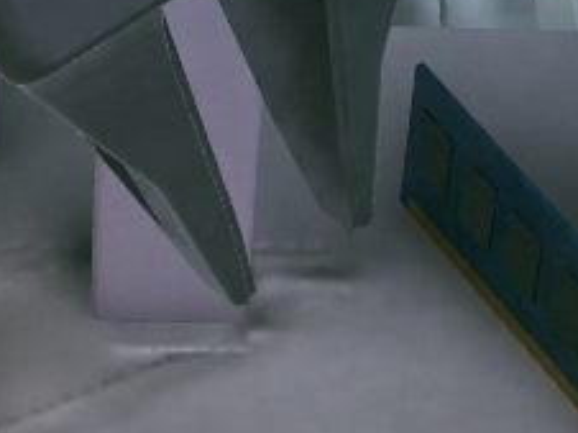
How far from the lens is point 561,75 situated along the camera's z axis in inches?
24.34

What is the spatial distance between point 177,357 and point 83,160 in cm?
4.8

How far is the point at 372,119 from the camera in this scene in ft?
1.381

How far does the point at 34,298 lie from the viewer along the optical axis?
1.868 feet

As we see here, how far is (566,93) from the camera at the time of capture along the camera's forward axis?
0.615 meters

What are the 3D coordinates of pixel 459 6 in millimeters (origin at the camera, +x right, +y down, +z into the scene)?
(30, -36, 638)

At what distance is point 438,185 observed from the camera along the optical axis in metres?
0.576

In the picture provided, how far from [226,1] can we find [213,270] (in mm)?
33

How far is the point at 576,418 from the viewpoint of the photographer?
557 millimetres

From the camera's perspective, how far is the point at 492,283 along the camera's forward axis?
22.49 inches

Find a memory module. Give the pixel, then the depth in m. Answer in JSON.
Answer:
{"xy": [561, 301], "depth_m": 0.551}

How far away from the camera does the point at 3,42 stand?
329 mm

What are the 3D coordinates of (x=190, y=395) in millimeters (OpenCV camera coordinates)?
(-15, 27, 555)
